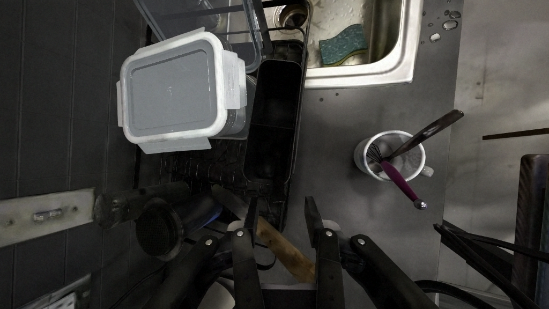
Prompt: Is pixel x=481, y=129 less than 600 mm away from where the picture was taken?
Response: No

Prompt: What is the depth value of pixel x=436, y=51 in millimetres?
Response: 282 mm

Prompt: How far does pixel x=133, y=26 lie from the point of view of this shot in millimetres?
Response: 349 mm

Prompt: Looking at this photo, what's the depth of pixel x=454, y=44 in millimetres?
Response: 275 mm

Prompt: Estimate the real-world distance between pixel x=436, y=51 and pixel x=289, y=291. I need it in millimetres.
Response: 420 mm

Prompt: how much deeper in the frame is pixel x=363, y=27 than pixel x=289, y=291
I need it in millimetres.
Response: 351 mm

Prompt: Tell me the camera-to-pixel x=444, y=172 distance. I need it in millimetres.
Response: 279 mm

